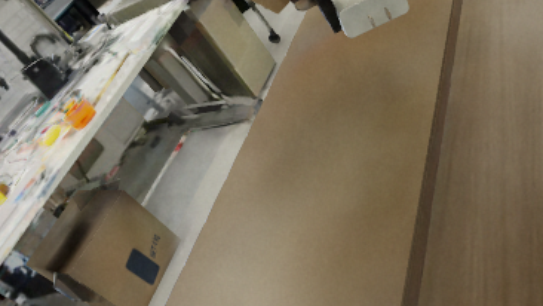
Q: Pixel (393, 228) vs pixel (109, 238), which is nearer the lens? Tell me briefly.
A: Pixel (393, 228), by the look of it.
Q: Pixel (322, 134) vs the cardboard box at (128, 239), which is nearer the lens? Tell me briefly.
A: Pixel (322, 134), by the look of it.
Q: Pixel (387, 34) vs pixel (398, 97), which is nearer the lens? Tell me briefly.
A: Pixel (398, 97), by the look of it.
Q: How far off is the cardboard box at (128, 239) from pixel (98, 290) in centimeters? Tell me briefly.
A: That's roughly 17.6 cm.
